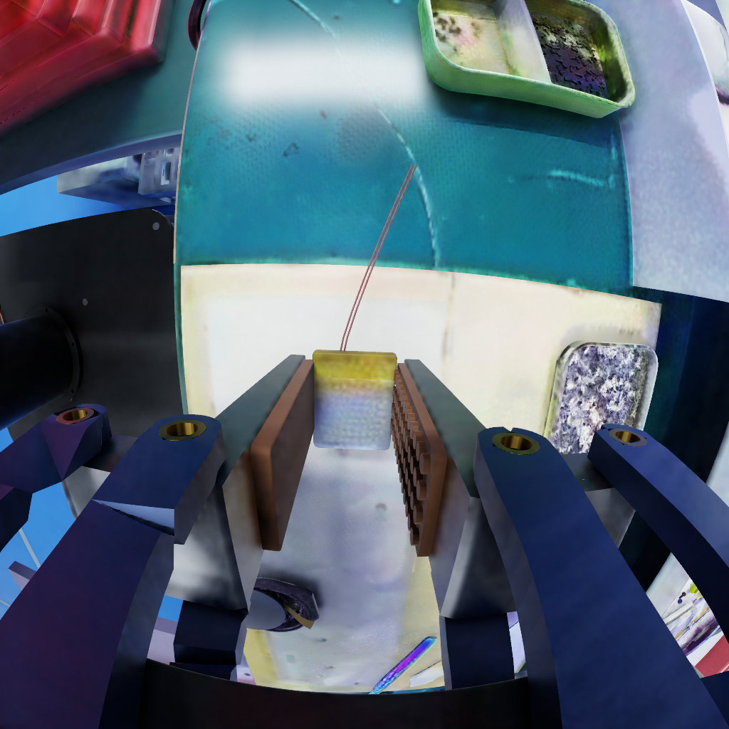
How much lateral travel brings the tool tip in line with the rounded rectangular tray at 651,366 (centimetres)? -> right 14.6 centimetres
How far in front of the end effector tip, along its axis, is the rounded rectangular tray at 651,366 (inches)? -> about 1.6 inches
